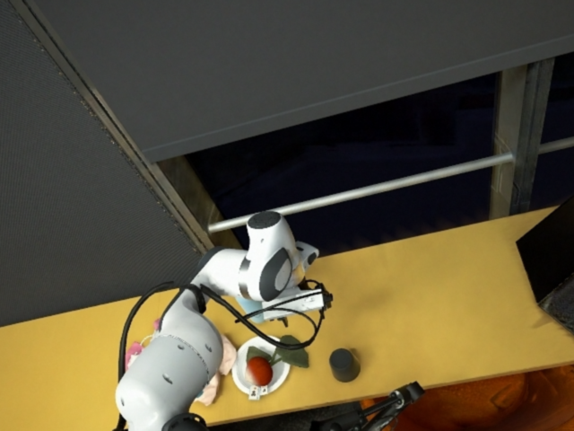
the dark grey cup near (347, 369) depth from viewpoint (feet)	4
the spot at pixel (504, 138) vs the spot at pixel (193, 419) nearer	spot at pixel (193, 419)
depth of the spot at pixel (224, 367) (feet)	5
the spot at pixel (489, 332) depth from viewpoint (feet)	4
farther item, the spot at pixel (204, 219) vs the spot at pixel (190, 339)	spot at pixel (204, 219)
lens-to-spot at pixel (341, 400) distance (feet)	4
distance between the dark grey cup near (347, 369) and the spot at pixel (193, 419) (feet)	2
